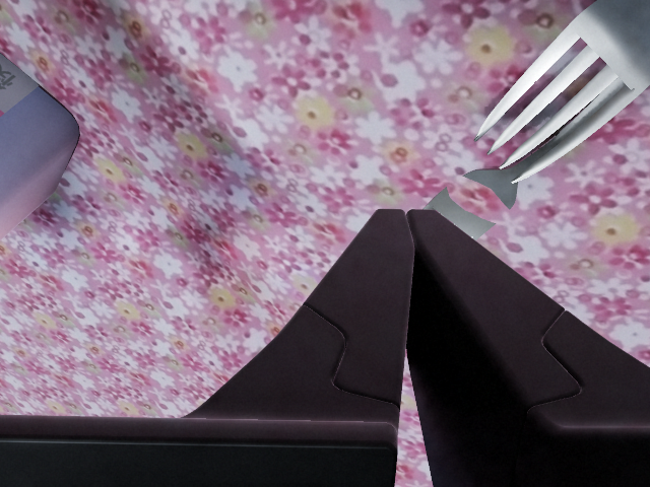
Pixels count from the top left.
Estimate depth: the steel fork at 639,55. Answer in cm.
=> 19.0 centimetres
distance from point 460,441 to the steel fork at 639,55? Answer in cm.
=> 14.7 centimetres
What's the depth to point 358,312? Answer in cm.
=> 7.4 centimetres
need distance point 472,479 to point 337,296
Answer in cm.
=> 2.2 centimetres
